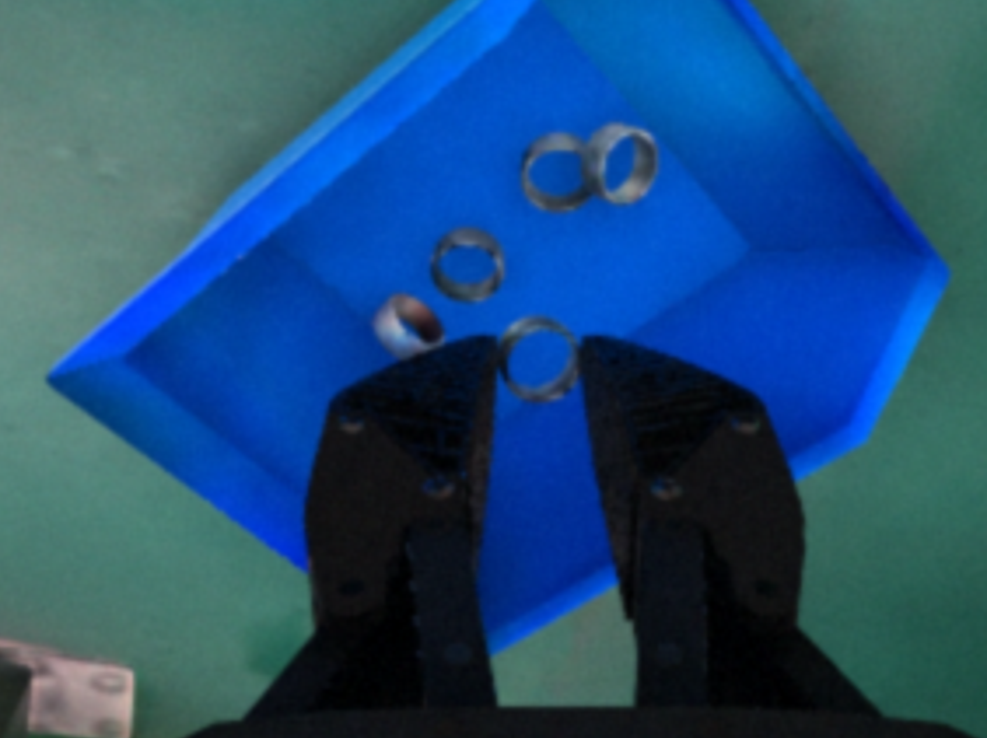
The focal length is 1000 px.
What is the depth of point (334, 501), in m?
0.147
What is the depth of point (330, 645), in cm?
12.6
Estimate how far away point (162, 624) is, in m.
0.322
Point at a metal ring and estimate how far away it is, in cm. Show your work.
Location: (558, 389)
Edges: (539, 314), (539, 402)
Size in pixels = 402 - 314 = 88 px
Physical size ~ 2.0 cm
Distance = focal length * physical size / size in pixels = 1000 * 2.0 / 88 = 22.7 cm
